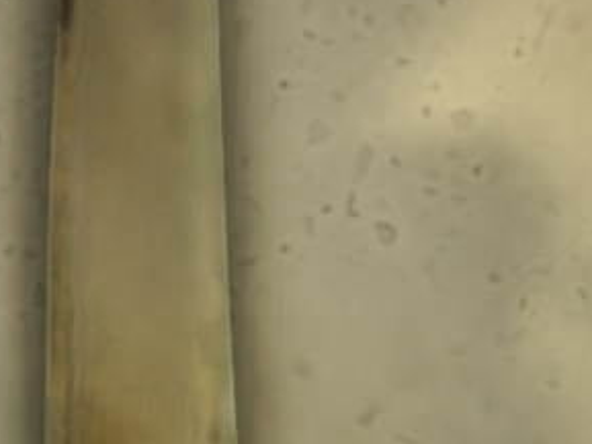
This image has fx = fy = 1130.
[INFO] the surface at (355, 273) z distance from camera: 17.0 cm.
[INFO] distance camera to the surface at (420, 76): 17.4 cm.
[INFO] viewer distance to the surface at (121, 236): 15.4 cm.
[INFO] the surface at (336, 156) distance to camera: 17.1 cm.
